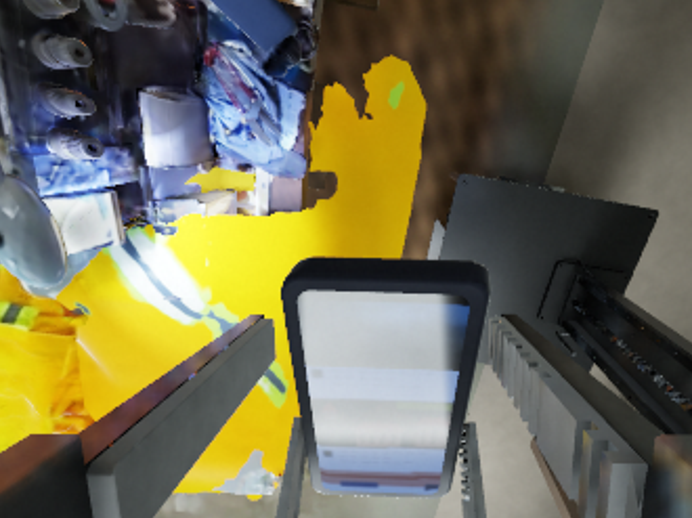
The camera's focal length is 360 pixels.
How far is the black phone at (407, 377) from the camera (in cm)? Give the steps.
Actual size ≈ 7.9 cm
Opposite edges: (293, 374), (473, 380)
Size in pixels = sqrt((473 - 293)^2 + (380 - 374)^2) = 180 px
Depth = focal length * actual size / size in pixels = 360 * 7.9 / 180 = 15.8 cm
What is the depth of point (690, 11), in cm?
101.0
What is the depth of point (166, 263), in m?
0.40
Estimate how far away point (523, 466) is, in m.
1.58
